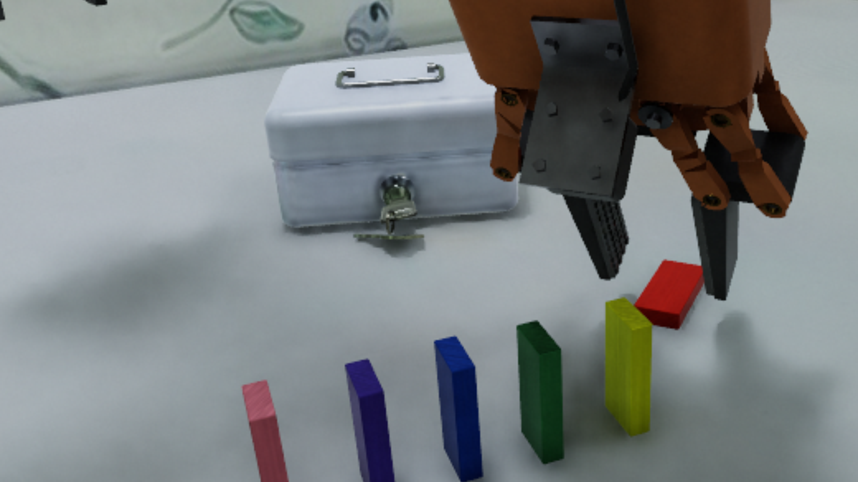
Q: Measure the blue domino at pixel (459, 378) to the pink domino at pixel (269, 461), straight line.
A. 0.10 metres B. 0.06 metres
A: B
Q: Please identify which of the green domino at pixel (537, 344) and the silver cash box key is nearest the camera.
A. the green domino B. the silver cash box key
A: A
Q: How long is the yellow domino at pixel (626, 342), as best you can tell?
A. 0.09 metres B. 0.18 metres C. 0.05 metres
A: C
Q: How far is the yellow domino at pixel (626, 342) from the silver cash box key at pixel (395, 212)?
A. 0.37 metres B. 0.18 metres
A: B
